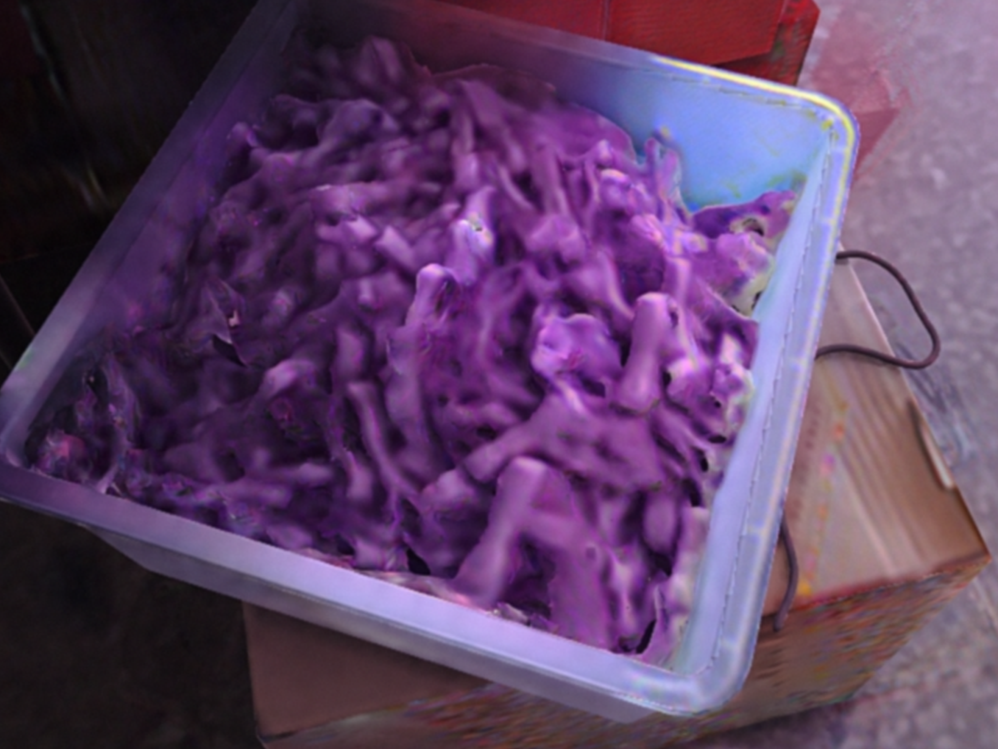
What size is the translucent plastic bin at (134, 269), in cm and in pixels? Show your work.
Actual size ≈ 29.5 cm
Edges: (88, 255), (799, 426)
Size in pixels = √((799 − 88)² + (426 − 255)²) = 731 px
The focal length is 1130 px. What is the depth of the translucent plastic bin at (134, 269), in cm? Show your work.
Depth = focal length × actual size / size in pixels = 1130 × 29.5 / 731 = 45.6 cm
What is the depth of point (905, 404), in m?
0.602
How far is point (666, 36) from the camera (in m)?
0.628
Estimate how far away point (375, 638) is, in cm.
50.3
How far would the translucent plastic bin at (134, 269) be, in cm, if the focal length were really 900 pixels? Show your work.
Depth = focal length × actual size / size in pixels = 900 × 29.5 / 731 = 36.3 cm
